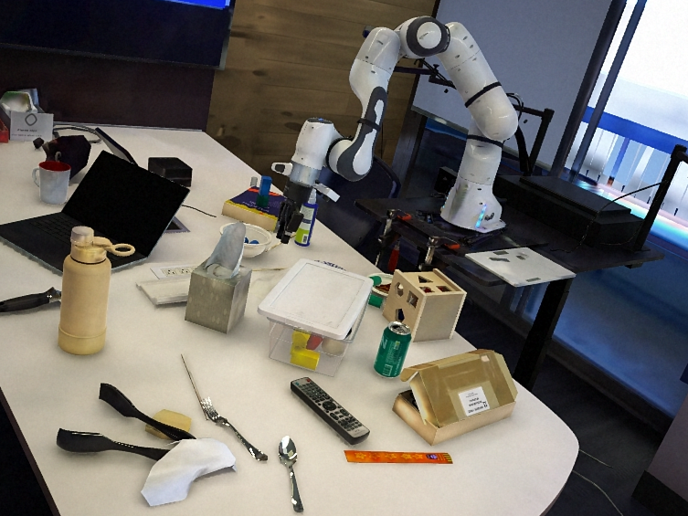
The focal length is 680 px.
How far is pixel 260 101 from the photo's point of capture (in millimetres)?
3575

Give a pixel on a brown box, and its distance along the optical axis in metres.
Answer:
(456, 400), 1.407 metres

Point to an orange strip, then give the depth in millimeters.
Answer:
[416,457], 1315 millimeters

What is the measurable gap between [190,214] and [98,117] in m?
0.930

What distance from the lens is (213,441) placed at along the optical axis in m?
1.181

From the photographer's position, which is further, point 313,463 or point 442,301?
point 442,301

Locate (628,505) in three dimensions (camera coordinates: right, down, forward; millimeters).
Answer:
(1067, 930, 2544)

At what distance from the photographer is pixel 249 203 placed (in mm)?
2264

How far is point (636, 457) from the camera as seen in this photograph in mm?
2850

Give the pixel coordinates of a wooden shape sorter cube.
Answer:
(441, 320)

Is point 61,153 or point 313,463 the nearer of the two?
point 313,463

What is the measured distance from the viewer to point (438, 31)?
5.895ft

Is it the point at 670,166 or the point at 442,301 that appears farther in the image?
the point at 670,166

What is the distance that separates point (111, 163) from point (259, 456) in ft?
3.616

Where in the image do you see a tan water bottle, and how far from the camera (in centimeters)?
(90, 329), 135.8 centimeters

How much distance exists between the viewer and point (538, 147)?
8.707ft

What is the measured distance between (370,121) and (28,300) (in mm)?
953

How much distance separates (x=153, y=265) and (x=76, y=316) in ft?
1.564

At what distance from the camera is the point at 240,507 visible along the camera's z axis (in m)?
1.104

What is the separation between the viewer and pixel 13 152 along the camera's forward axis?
7.630 feet

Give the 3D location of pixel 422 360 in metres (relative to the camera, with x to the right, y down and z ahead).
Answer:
(0.194, 0.252, 1.670)
